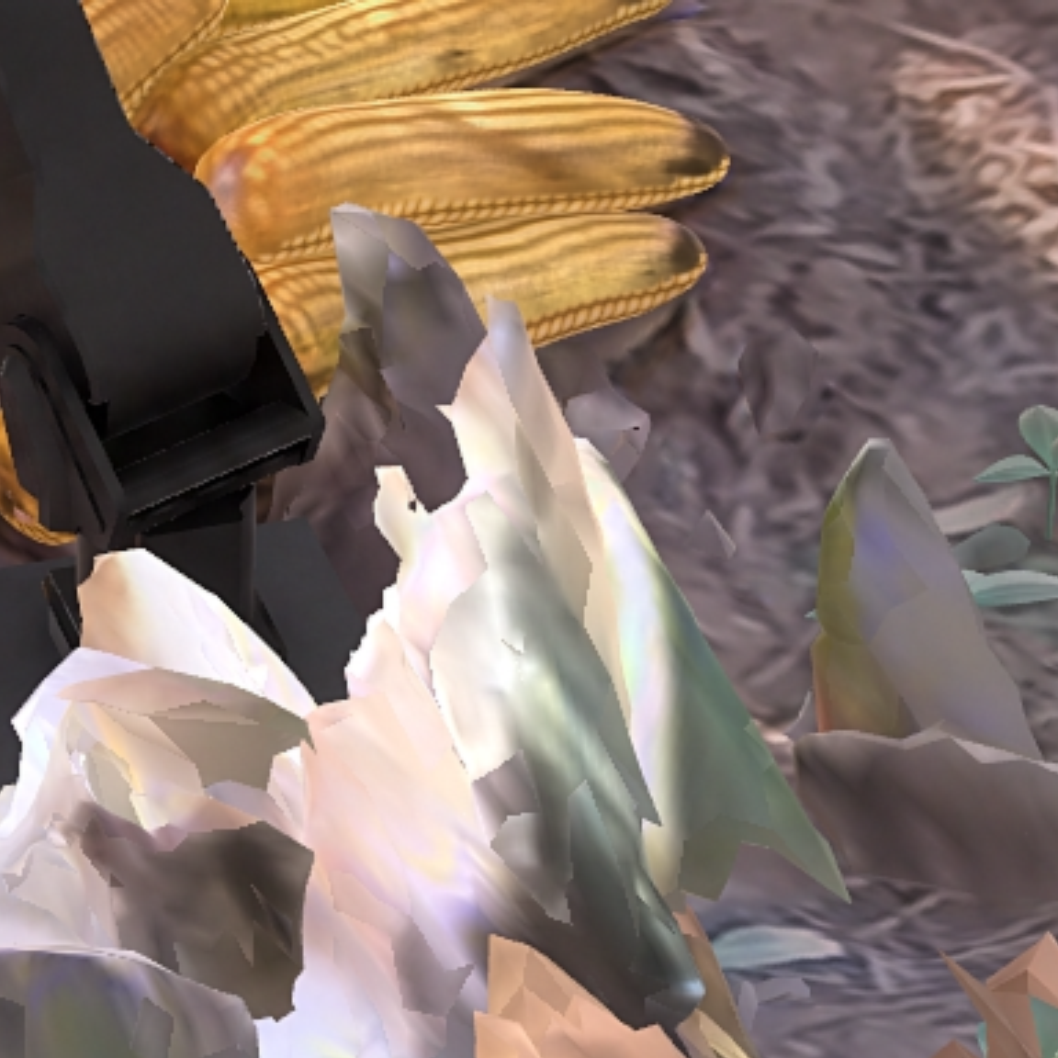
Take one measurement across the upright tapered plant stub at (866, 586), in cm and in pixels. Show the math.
True size ≈ 3.6 cm
Edges: (818, 582), (925, 591)
Size in pixels = √((925 − 818)² + (591 − 582)²) = 107 px
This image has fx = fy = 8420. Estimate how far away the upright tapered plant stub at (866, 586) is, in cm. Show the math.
Depth = focal length × true size ÷ size in pixels = 8420 × 3.6 ÷ 107 = 283.3 cm
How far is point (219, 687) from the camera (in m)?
2.103
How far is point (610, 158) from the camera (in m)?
2.980
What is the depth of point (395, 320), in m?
2.844
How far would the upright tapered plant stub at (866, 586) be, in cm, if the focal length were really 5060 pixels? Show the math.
Depth = focal length × true size ÷ size in pixels = 5060 × 3.6 ÷ 107 = 170.2 cm
